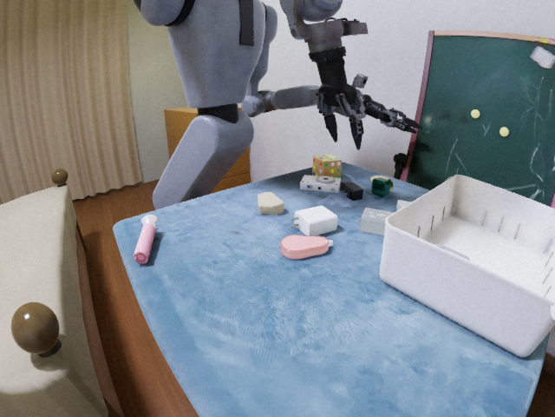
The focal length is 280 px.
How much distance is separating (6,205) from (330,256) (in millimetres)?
1857

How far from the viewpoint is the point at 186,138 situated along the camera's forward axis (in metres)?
0.805

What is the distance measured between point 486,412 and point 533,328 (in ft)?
0.321

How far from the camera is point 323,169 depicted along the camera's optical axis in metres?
0.691

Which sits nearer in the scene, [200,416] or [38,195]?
[200,416]

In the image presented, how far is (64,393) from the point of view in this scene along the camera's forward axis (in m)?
0.383

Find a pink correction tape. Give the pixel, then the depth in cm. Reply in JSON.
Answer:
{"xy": [319, 247], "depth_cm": 41.5}

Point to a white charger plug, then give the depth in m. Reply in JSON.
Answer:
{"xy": [310, 222], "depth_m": 0.458}

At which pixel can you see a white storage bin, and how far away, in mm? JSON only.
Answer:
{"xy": [516, 289], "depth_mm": 202}

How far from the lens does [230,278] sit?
376 millimetres

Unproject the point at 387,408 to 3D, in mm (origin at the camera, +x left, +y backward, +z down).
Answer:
(-98, -196, 178)

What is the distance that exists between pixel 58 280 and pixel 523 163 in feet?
4.518

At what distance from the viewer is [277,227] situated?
50.4cm

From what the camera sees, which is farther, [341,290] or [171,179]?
[171,179]

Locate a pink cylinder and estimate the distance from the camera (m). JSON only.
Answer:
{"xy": [138, 254], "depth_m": 0.391}

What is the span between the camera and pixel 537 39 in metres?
0.483

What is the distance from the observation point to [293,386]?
0.228 metres

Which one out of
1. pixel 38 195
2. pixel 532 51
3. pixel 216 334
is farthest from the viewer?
pixel 38 195

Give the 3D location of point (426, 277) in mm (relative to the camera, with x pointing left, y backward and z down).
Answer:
(-173, -294, 80)

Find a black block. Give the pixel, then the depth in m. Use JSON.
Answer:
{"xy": [346, 188], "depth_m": 0.617}

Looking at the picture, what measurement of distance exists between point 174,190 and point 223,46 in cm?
51.2

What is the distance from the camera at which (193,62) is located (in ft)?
2.101
